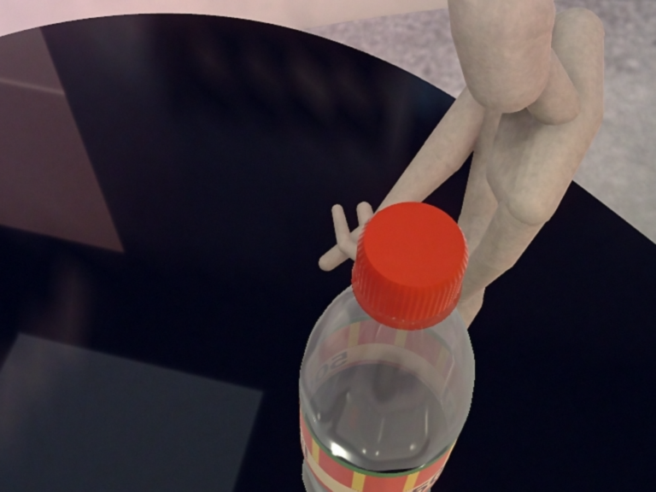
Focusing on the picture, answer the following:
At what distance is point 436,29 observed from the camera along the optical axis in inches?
44.74

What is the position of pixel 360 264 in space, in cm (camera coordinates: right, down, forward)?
(0.9, 0.5, 21.4)

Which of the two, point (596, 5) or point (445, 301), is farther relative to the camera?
point (596, 5)

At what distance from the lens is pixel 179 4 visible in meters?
1.162

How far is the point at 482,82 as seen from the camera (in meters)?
0.304

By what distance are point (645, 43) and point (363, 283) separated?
3.462 feet

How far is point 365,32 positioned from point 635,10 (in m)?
0.399

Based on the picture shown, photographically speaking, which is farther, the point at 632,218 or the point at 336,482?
the point at 632,218

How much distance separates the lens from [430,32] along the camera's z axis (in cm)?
113.3

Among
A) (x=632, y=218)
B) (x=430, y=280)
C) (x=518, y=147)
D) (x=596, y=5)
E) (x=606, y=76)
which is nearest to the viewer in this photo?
(x=430, y=280)

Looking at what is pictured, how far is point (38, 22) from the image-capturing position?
3.729 ft

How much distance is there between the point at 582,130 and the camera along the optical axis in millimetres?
330

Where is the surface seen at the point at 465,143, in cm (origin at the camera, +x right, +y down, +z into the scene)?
(7.8, -5.8, 45.6)

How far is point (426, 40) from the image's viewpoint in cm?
112.4

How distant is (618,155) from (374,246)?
89.0 cm

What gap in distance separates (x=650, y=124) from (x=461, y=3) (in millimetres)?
847

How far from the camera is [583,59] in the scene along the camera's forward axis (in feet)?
1.104

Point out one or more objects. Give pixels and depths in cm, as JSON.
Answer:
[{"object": "cola bottle", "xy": [387, 412], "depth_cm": 25.2}]
